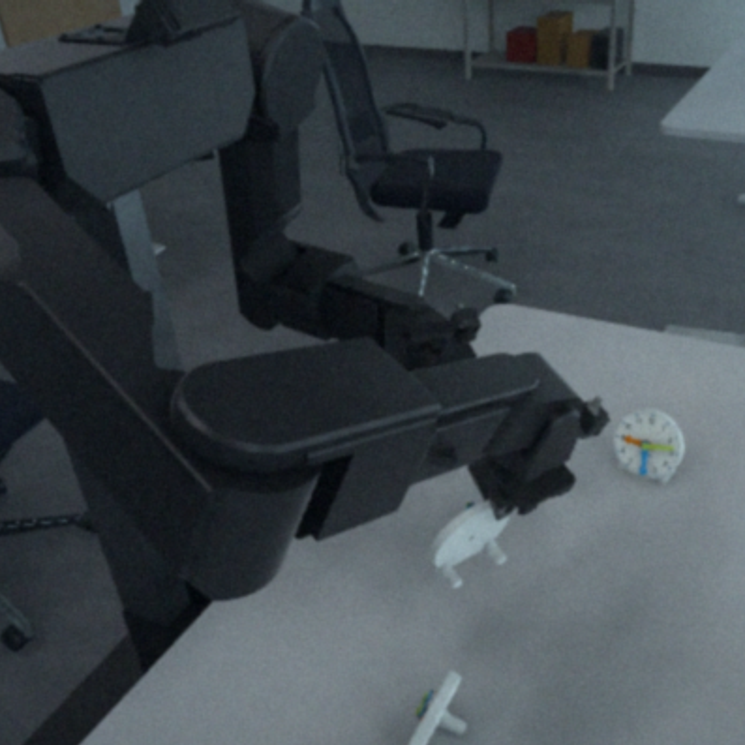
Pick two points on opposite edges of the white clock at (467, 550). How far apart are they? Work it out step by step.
Physical size ≈ 7.9 cm
Edges: (442, 577), (497, 520)
Apparent size = √((497 − 442)² + (577 − 520)²) = 79 px
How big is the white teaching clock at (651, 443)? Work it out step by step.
Physical size ≈ 9.4 cm
Edges: (613, 431), (682, 454)
Apparent size = √((682 − 613)² + (454 − 431)²) = 73 px
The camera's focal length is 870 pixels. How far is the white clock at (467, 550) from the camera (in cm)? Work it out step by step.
Depth = focal length × physical size ÷ apparent size = 870 × 7.9 ÷ 79 = 87.0 cm
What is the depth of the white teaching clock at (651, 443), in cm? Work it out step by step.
Depth = focal length × physical size ÷ apparent size = 870 × 9.4 ÷ 73 = 112.0 cm
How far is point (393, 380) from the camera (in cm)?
55.7
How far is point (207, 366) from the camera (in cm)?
49.0
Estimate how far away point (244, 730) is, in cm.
84.3
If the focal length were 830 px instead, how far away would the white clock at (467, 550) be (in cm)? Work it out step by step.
Depth = focal length × physical size ÷ apparent size = 830 × 7.9 ÷ 79 = 83.0 cm
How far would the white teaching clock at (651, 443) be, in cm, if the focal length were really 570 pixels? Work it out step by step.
Depth = focal length × physical size ÷ apparent size = 570 × 9.4 ÷ 73 = 73.4 cm
